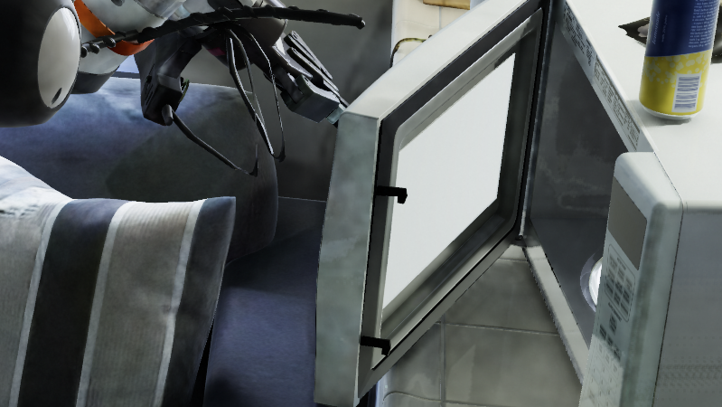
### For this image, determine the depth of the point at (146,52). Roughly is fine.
2.4 metres

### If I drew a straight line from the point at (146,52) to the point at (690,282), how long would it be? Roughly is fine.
0.5 metres

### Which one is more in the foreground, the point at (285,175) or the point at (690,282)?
The point at (690,282)

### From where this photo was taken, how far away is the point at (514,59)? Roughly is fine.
2.7 metres

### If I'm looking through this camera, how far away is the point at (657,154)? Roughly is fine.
2.3 metres

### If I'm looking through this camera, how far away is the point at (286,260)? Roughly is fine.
3.5 metres

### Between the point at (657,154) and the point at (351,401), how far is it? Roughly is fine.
0.4 metres

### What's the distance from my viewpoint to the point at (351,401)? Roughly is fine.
2.5 metres

